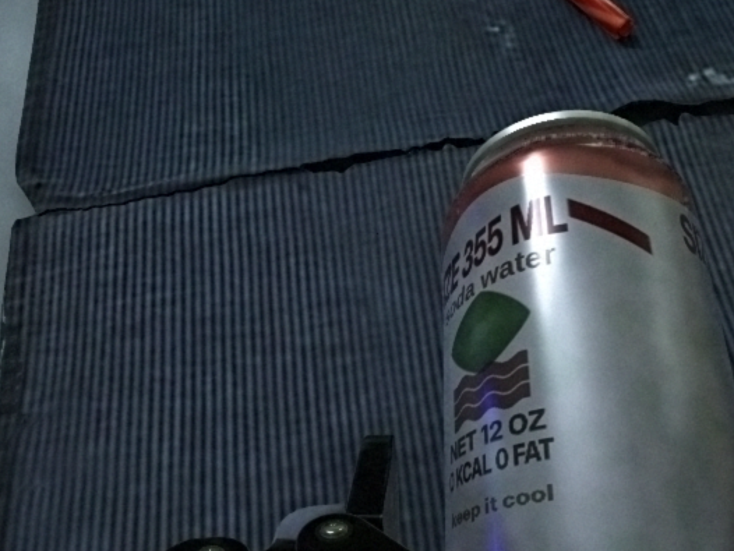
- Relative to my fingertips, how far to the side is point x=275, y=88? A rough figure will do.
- Left: 10cm.
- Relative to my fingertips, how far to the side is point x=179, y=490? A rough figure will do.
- Left: 11cm.
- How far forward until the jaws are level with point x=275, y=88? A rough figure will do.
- 13cm.
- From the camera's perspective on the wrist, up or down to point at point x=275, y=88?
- Up.
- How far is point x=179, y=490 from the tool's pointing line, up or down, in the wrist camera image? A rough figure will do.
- Down: 2cm.
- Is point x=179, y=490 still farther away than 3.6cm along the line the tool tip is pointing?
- No.
